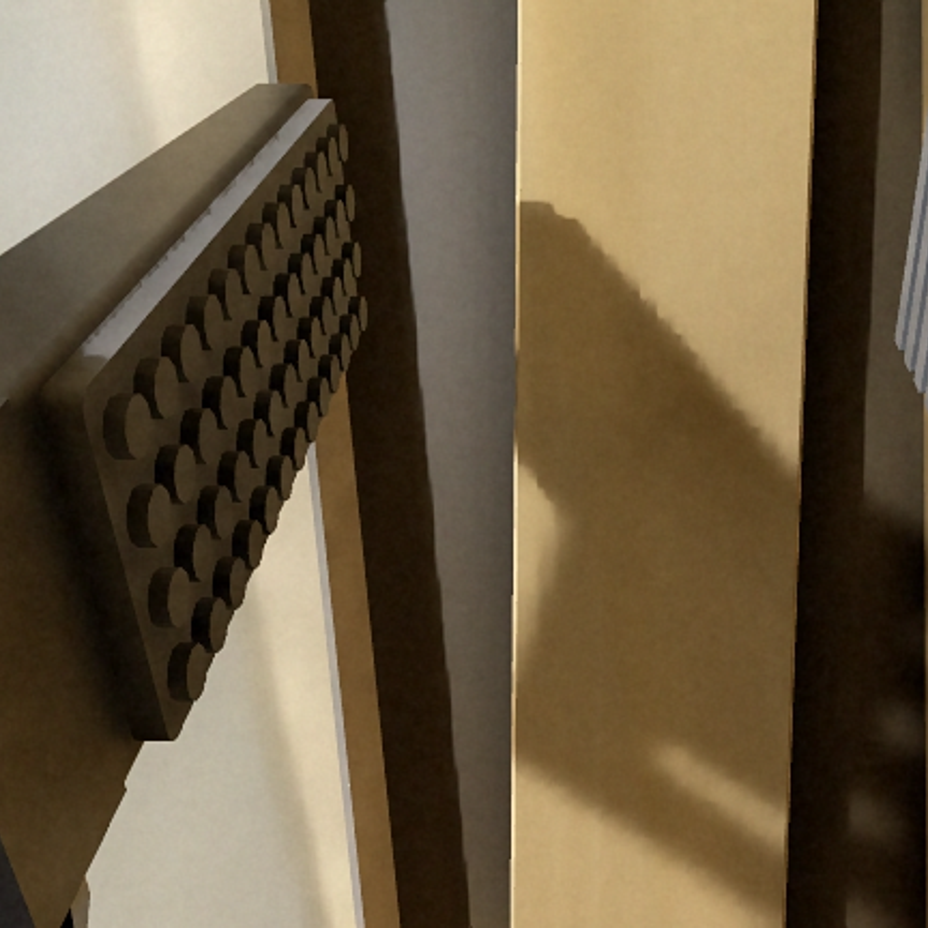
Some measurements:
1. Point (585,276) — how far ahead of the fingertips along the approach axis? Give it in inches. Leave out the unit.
0.9
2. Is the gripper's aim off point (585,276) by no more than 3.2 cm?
yes
